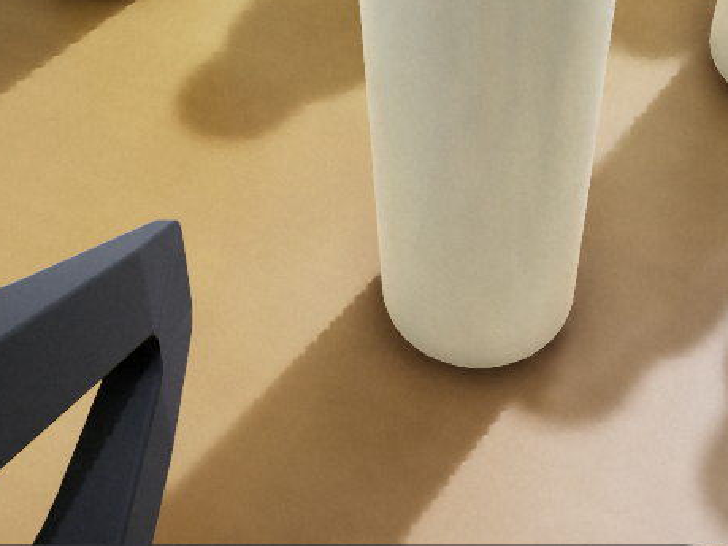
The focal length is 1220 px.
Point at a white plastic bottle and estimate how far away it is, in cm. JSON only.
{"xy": [506, 159], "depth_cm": 17.6}
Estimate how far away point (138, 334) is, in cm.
12.0
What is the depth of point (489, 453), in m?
0.214
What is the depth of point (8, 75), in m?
0.269
